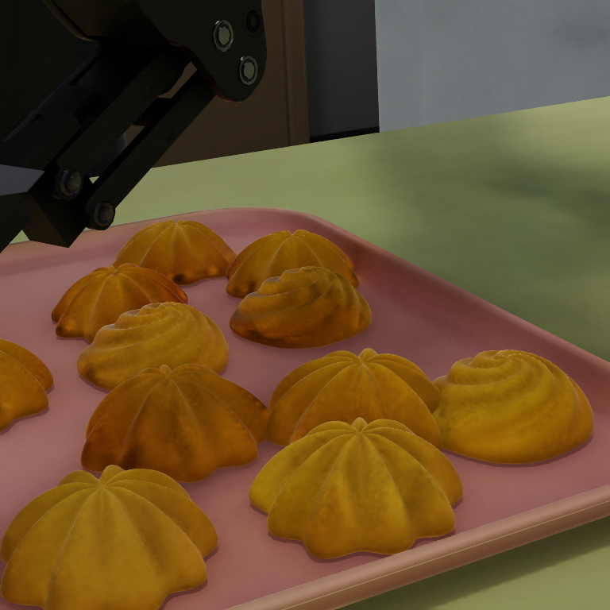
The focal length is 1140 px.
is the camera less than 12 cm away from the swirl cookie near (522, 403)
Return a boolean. false
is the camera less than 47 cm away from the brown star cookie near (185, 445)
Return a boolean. true
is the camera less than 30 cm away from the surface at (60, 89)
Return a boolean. true
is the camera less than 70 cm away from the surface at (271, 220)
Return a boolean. true
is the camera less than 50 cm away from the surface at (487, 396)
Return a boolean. true
